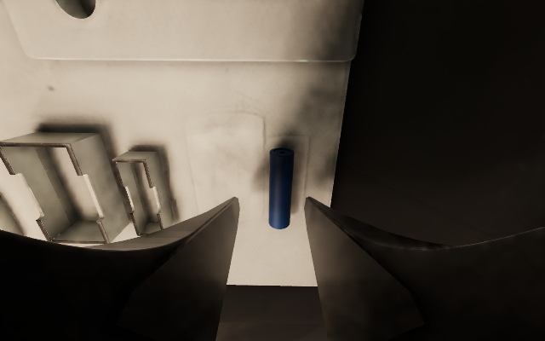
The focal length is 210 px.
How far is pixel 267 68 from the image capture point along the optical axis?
0.110 metres

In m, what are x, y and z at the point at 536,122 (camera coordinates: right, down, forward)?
(0.156, -0.028, 0.126)

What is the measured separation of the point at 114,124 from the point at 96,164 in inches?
1.02

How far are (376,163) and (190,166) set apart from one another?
119mm

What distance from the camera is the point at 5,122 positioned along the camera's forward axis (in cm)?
12.4

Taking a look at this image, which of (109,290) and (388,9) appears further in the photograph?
(388,9)

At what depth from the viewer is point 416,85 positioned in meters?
0.119

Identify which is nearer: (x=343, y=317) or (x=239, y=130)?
(x=343, y=317)

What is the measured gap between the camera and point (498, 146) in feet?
0.435

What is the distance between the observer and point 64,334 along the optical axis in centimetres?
2.5

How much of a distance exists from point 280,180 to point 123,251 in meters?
0.092

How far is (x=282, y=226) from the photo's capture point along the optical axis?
0.443 ft

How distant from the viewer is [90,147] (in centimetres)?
12.0

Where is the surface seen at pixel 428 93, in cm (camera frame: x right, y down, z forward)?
(8.8, -4.3, 12.0)

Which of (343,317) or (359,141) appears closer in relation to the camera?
(343,317)

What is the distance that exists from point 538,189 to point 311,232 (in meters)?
0.166

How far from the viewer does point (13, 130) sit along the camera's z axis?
0.413ft

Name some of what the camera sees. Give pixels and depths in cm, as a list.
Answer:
- thin blue rod [279,158]: 11.6 cm
